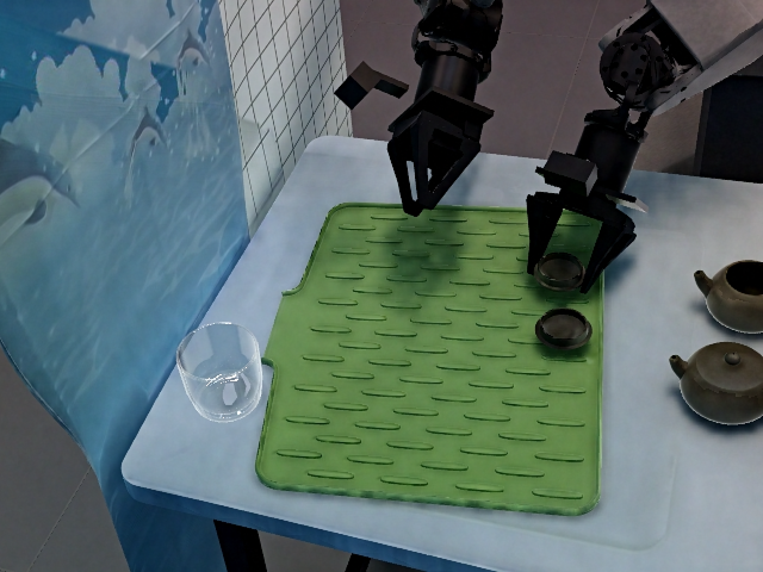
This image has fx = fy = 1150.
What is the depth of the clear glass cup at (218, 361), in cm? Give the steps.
Physical size ~ 9.3 cm
Edges: (213, 323), (227, 421)
Size in the image = sqrt((227 - 213)**2 + (421 - 323)**2) = 99 px
Depth = focal length * physical size / size in the image = 1150 * 9.3 / 99 = 108.0 cm
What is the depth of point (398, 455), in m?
1.024
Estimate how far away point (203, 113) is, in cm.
113.9
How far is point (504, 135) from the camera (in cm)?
263.2
